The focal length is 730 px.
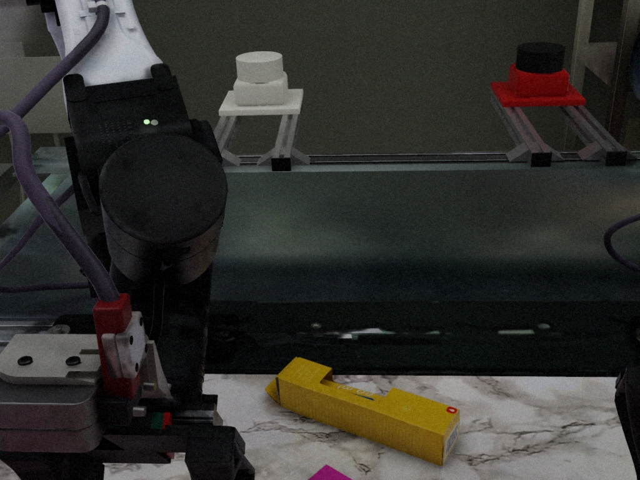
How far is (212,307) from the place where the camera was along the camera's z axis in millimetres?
827

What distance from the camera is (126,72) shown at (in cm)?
44.3

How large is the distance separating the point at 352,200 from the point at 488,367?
42.1 centimetres

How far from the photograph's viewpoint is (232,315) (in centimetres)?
79.5

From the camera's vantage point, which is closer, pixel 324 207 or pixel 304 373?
pixel 304 373

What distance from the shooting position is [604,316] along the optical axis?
785 millimetres

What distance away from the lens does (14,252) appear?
2.347 feet

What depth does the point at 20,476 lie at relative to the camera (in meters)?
0.347

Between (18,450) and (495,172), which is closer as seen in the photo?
(18,450)

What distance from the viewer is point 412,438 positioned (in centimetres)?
60.8

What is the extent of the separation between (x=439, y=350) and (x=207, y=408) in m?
0.435

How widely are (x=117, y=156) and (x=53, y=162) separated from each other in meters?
0.991

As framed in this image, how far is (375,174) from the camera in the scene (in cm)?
115.7

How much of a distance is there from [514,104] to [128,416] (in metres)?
1.198

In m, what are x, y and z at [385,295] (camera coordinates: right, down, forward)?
(0.075, 0.064, 0.840)

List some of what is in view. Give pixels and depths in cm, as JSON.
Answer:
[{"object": "yellow toothpaste box", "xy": [409, 424], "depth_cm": 60.4}]

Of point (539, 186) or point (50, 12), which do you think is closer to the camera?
point (50, 12)

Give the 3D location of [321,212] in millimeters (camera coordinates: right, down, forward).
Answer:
(2, -39, 1042)
